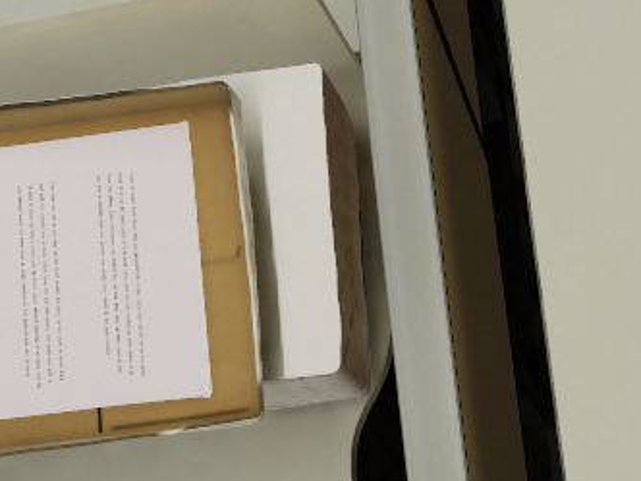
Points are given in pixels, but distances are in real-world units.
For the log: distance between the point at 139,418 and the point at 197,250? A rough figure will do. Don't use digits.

Thirteen centimetres.

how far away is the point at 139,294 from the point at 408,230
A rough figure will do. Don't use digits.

Twenty-two centimetres.

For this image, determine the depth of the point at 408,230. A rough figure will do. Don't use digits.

One hundred twelve centimetres.

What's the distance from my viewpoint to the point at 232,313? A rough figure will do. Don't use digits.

One hundred twenty-one centimetres.

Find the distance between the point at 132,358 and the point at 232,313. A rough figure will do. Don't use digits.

Eight centimetres.

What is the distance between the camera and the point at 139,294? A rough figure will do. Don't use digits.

One hundred twenty-three centimetres.

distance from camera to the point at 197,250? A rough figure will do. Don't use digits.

One hundred twenty-three centimetres.

